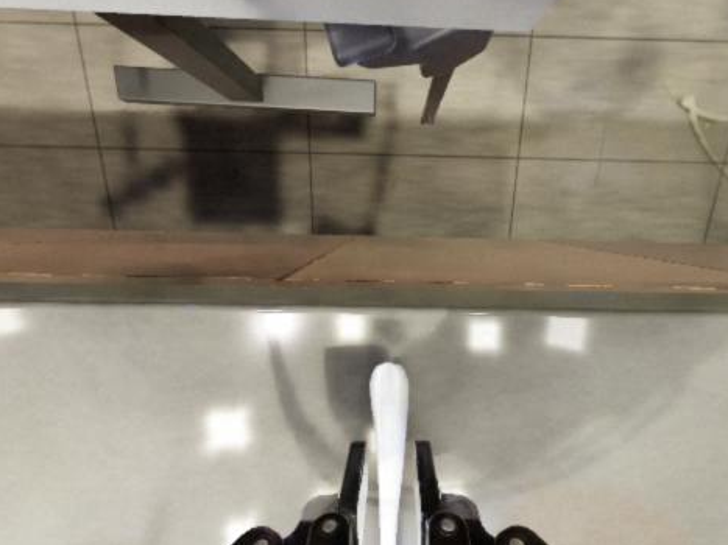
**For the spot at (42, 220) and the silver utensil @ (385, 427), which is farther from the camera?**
That would be the spot at (42, 220).

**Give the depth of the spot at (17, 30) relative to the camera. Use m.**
It's roughly 1.056 metres from the lens.

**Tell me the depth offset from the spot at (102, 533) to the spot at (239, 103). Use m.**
by 0.679 metres

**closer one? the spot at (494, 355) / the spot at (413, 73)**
That would be the spot at (494, 355).

